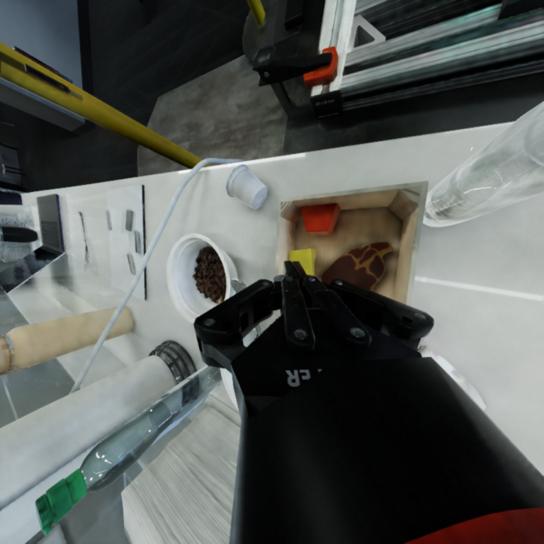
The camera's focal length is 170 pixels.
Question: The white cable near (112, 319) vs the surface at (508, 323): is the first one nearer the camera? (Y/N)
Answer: N.

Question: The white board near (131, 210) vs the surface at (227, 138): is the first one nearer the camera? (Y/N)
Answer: Y.

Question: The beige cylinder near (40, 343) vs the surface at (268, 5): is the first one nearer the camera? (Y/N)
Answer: Y.

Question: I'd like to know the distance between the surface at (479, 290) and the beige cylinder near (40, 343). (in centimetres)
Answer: Looks like 74.9 centimetres.

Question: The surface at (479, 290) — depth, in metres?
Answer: I'd estimate 0.167 metres.

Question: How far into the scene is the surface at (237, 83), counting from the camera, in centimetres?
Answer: Maybe 123.4 centimetres.

